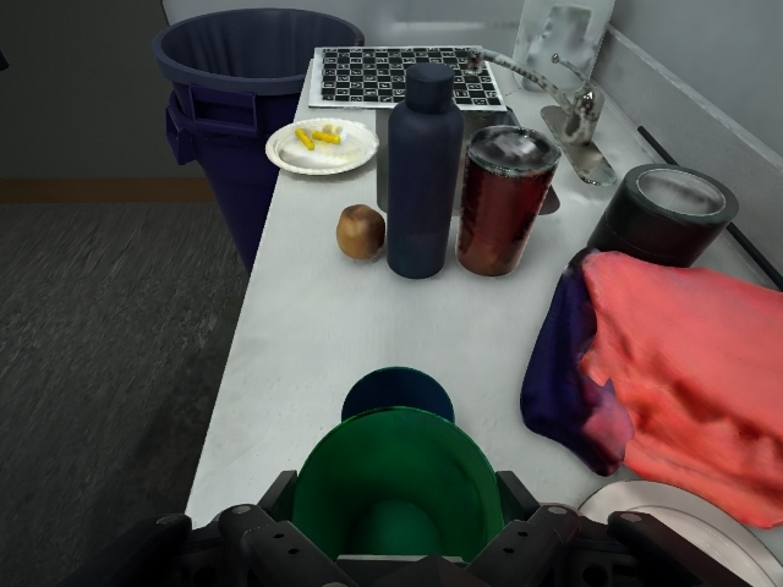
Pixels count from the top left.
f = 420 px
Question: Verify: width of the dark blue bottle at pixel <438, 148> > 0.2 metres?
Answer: No

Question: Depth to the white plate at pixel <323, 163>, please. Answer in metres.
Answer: Around 0.667 metres.

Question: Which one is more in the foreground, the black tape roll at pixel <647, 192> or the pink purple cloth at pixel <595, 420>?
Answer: The pink purple cloth is closer.

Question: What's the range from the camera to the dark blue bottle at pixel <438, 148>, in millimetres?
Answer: Roughly 372 millimetres from the viewpoint.

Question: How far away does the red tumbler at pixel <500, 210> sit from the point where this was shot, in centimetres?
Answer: Around 42.1 centimetres.

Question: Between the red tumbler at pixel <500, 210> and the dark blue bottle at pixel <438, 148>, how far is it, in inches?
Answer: 3.7 inches

